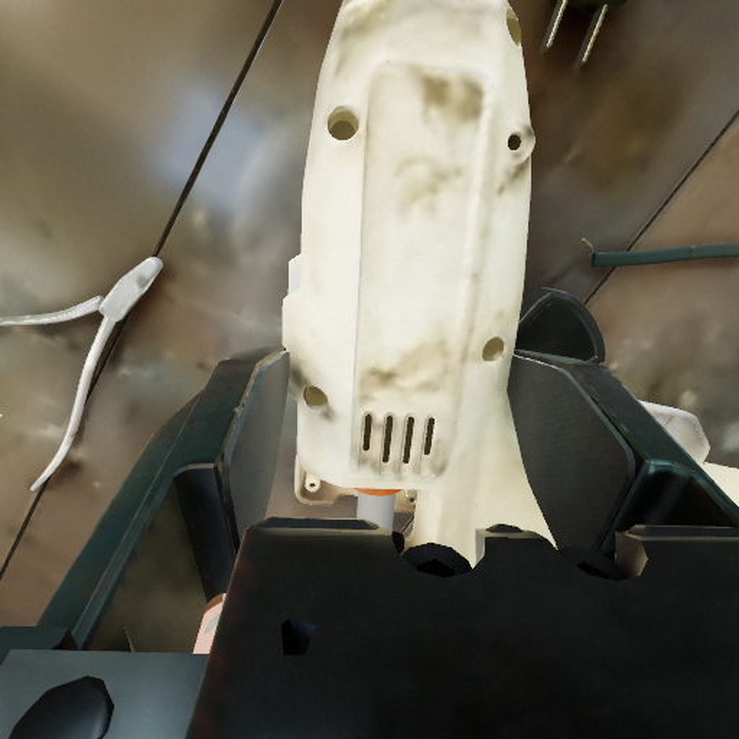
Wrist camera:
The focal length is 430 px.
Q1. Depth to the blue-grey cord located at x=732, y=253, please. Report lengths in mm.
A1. 160mm

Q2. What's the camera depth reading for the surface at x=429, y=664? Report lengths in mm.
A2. 21mm

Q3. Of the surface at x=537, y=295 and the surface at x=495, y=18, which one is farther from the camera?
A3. the surface at x=537, y=295

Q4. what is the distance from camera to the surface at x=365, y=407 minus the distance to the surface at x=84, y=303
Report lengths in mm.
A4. -60mm

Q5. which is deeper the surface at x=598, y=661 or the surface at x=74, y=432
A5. the surface at x=74, y=432

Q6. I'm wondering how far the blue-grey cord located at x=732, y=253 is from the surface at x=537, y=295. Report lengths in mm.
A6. 80mm

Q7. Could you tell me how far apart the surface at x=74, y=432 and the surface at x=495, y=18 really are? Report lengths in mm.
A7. 193mm

